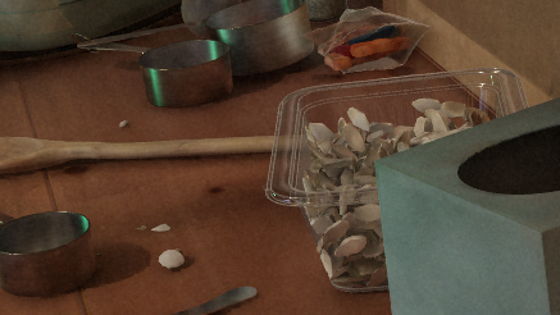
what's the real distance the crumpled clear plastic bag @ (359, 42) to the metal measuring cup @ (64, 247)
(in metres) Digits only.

0.368

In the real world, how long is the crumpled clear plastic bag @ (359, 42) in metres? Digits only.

0.083

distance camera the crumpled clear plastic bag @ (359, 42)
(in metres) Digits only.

1.230

